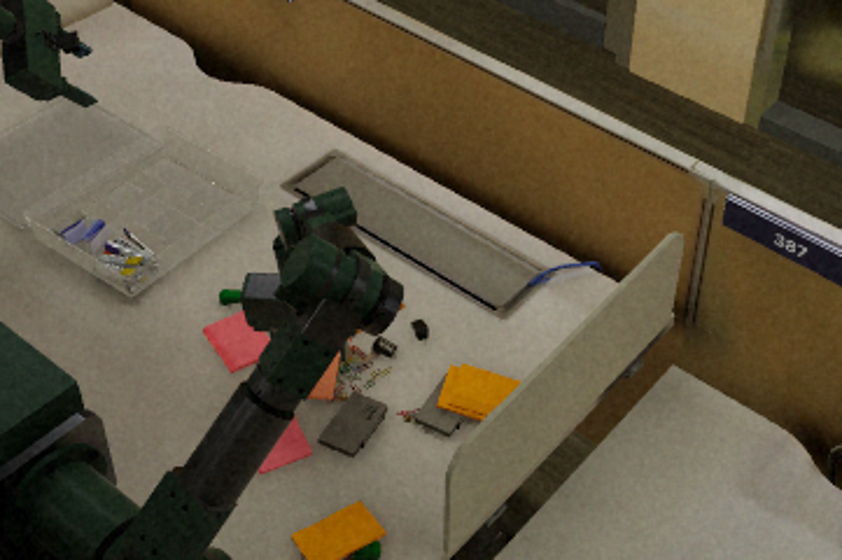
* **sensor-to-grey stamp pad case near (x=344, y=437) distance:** 1.75 meters.
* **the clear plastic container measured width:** 0.30 meters.
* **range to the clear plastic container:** 2.12 meters.
